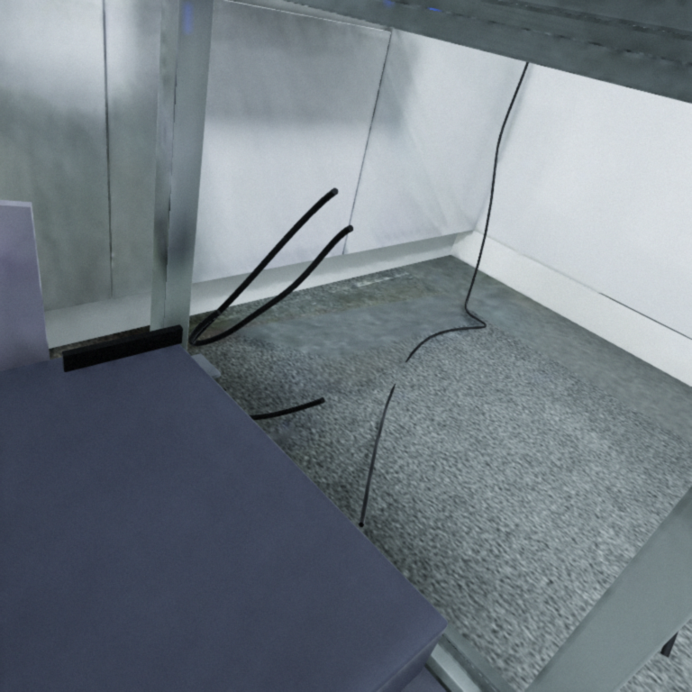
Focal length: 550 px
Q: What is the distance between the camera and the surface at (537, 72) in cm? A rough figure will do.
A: approximately 155 cm
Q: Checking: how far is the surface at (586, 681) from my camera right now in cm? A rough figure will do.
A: approximately 42 cm
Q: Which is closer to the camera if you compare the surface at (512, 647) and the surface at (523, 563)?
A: the surface at (512, 647)
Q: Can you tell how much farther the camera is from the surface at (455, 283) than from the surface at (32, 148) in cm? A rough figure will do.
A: approximately 90 cm
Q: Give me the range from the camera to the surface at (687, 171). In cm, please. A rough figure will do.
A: approximately 135 cm
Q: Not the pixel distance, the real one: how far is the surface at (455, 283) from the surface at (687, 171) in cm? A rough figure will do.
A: approximately 66 cm
